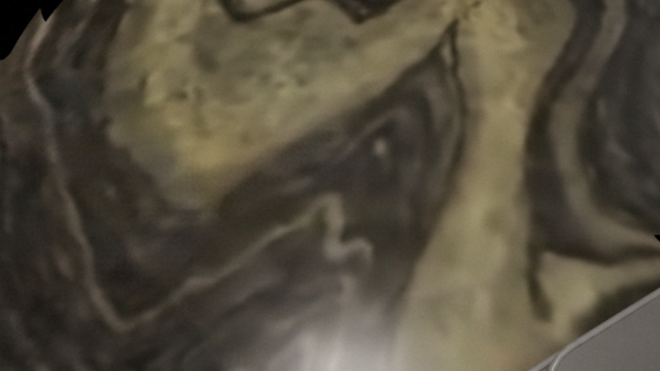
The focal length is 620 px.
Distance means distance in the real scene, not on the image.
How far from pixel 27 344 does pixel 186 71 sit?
13.5cm

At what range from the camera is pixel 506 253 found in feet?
0.794

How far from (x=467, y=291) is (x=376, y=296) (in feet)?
0.111

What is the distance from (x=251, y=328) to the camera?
0.225 meters

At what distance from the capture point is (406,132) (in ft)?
0.887

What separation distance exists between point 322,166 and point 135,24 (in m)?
0.123

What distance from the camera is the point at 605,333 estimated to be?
0.219m

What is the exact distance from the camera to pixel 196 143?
0.266m

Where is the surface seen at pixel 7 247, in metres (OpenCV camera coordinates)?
(-0.126, 0.024, 0.240)

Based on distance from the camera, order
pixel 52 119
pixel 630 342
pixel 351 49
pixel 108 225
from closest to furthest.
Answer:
pixel 630 342 < pixel 108 225 < pixel 52 119 < pixel 351 49

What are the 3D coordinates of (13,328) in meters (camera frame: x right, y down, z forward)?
(-0.115, 0.052, 0.223)

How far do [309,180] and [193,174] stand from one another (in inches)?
1.91

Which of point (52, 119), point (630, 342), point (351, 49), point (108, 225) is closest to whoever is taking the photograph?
point (630, 342)

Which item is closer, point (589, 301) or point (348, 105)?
point (589, 301)

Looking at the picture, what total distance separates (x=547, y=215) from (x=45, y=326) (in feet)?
0.644

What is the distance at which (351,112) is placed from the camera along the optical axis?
0.276 m

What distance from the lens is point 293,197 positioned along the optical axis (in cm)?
25.3

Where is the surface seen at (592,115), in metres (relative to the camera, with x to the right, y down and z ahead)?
(0.115, -0.031, 0.277)

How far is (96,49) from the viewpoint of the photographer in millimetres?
293

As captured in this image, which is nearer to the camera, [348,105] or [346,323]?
[346,323]

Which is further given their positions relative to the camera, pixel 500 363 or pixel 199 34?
pixel 199 34

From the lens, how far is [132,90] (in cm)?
28.0
